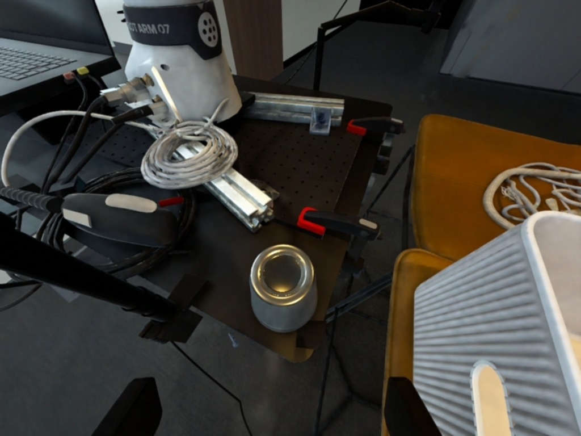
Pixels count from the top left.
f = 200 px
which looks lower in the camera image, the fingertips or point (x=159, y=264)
the fingertips
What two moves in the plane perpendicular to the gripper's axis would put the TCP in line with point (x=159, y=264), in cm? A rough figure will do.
16 centimetres to the left and 4 centimetres down
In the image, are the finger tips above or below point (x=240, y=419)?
above
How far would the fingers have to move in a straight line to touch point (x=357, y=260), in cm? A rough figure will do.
25 centimetres
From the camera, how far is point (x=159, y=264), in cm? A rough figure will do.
26 centimetres
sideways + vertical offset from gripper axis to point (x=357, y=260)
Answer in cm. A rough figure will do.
11 centimetres to the right and 6 centimetres down
